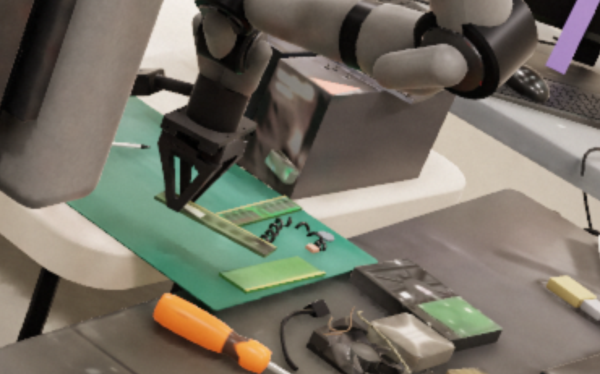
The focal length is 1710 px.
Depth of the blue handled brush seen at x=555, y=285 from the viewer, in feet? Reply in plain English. The camera sees the blue handled brush seen at x=555, y=285 at a depth of 6.7 ft.
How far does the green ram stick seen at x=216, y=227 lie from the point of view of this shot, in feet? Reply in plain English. The green ram stick seen at x=216, y=227 has a depth from the camera of 5.7 ft.
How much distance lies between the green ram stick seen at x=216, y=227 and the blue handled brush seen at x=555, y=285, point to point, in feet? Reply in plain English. The Euclidean distance from the green ram stick seen at x=216, y=227 to the blue handled brush seen at x=555, y=285 measures 1.7 ft.
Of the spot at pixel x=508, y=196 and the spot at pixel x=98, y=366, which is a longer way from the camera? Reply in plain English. For the spot at pixel x=508, y=196 versus the spot at pixel x=98, y=366, the deeper object is the spot at pixel x=508, y=196.
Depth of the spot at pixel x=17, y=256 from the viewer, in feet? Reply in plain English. The spot at pixel x=17, y=256 appears at a camera distance of 10.6 ft.
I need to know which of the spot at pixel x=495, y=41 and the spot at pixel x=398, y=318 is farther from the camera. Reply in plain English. Comparing the spot at pixel x=398, y=318 and the spot at pixel x=495, y=41, the more distant object is the spot at pixel x=398, y=318.
